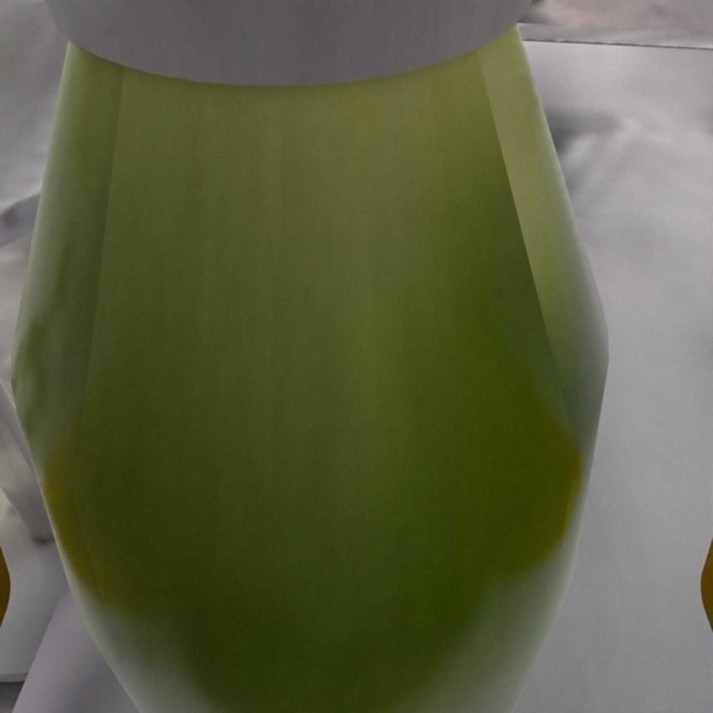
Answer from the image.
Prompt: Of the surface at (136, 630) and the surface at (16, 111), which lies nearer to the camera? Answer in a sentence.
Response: Comparing the surface at (136, 630) and the surface at (16, 111), the smaller distance from the camera belongs to the surface at (136, 630).

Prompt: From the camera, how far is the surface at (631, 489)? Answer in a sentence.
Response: The range from the camera to the surface at (631, 489) is 10.0 inches.

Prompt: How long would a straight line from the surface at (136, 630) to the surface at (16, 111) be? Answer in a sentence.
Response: Measured point to point, the surface at (136, 630) and the surface at (16, 111) are 16.4 inches apart.

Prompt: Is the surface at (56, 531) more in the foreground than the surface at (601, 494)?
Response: Yes

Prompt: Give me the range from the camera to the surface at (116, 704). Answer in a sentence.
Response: The depth of the surface at (116, 704) is 8.1 inches.

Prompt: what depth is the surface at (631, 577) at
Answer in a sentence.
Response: In camera coordinates, the surface at (631, 577) has a depth of 9.1 inches.

